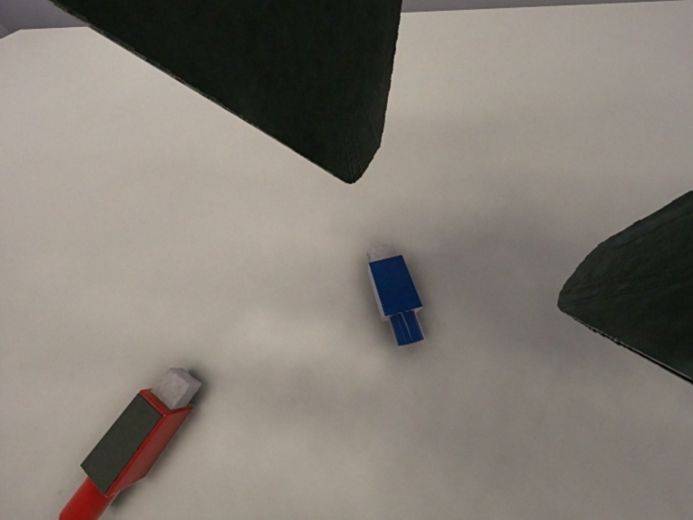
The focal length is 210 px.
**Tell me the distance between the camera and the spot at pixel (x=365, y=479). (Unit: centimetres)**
6.3 centimeters

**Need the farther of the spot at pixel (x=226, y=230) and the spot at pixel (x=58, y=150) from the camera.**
The spot at pixel (x=58, y=150)

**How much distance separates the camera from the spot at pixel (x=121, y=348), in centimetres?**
8.5 centimeters

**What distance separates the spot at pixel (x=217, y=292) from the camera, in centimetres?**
9.4 centimeters

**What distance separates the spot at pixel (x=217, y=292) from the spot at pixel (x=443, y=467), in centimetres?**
10.5 centimeters

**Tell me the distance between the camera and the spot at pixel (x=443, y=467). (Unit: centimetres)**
6.3 centimeters

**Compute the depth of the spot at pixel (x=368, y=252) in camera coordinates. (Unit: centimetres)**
8.6 centimeters

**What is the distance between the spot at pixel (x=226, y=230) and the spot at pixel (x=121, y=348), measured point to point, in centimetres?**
6.5 centimeters

